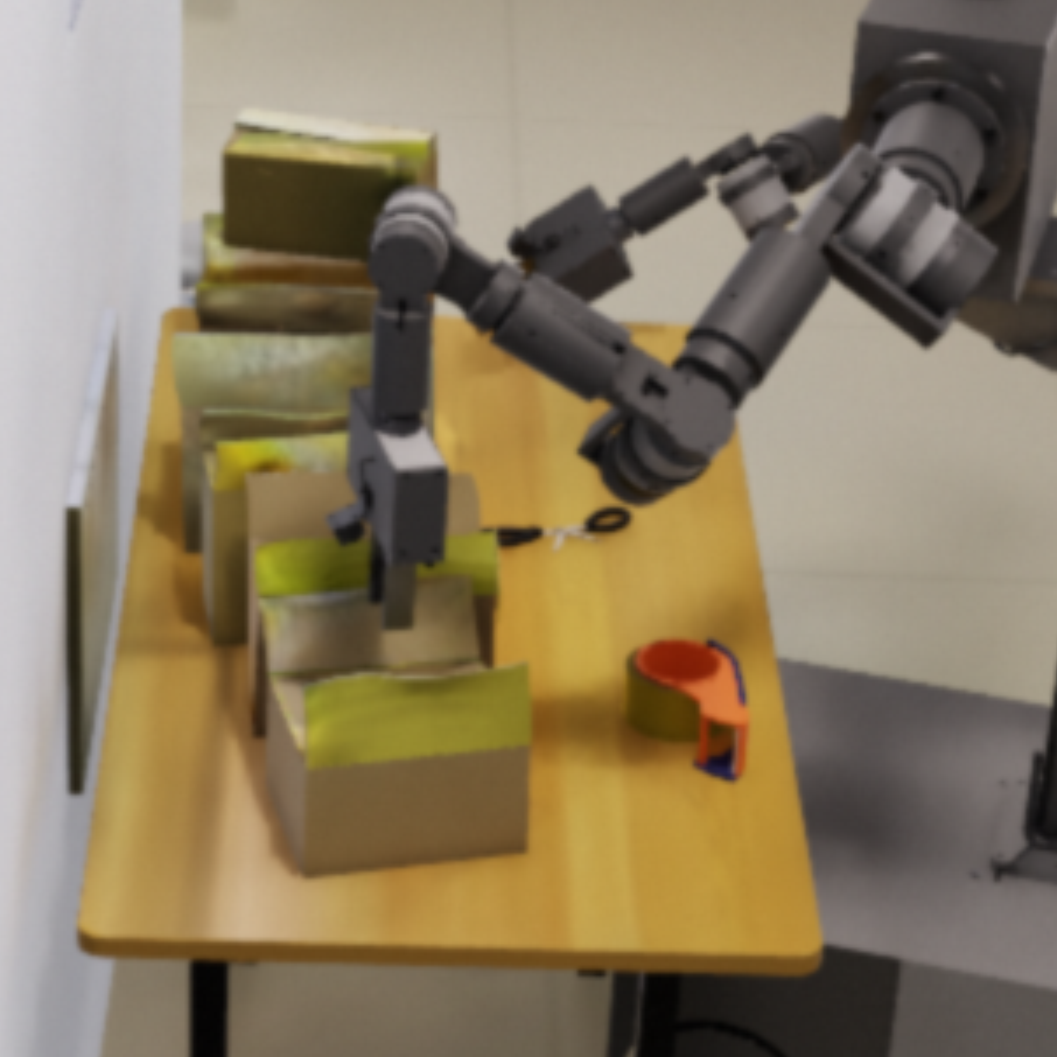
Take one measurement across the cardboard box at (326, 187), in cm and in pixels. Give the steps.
Actual size ≈ 14.9 cm
Endpoints: (317, 258), (335, 119)
Size in pixels = √((335 - 317)² + (258 - 119)²) = 140 px
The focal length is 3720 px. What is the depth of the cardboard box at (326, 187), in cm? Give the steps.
Distance from the camera = focal length · actual size / size in pixels = 3720 · 14.9 / 140 = 395.9 cm
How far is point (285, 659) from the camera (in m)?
3.113
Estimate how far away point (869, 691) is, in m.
4.073
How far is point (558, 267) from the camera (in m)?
3.758
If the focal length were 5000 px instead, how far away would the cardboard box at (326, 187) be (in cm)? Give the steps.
Distance from the camera = focal length · actual size / size in pixels = 5000 · 14.9 / 140 = 532.1 cm
